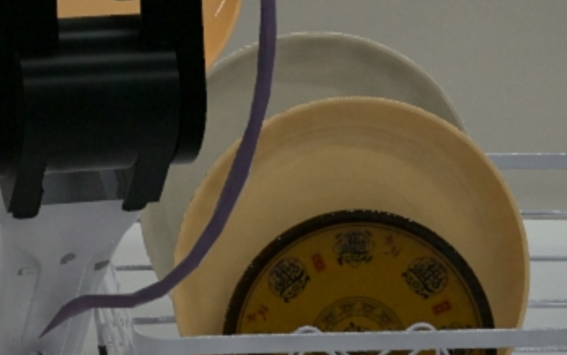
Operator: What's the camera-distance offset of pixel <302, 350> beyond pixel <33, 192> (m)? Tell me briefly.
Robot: Pixel <302, 350> sits 0.41 m further back.
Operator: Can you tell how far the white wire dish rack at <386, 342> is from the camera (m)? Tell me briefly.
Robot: I'd estimate 1.91 m.
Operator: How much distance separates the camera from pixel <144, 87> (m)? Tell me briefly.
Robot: Around 1.48 m.
